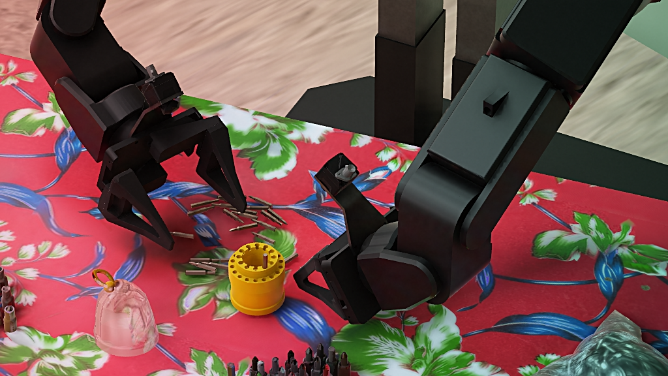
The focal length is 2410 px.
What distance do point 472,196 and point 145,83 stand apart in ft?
1.166

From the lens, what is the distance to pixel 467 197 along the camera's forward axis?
1966mm

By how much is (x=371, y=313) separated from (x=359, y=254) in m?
0.062

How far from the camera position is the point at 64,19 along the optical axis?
7.296ft

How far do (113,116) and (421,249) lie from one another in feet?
1.171

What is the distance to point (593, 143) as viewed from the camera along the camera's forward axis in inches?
121.17

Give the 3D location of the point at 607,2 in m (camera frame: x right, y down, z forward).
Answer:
(0.223, -0.151, 1.968)

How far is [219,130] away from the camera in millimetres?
2209

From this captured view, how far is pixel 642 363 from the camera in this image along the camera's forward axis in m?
2.049

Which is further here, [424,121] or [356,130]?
[356,130]

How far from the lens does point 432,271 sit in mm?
2001

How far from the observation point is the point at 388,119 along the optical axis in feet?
8.984

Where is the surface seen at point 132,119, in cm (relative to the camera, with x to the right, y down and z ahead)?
(-18.4, -6.2, 220.2)

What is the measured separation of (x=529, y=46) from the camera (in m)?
1.959

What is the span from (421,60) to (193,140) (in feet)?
1.763

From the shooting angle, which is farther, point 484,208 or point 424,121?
point 424,121

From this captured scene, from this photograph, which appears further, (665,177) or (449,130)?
(665,177)
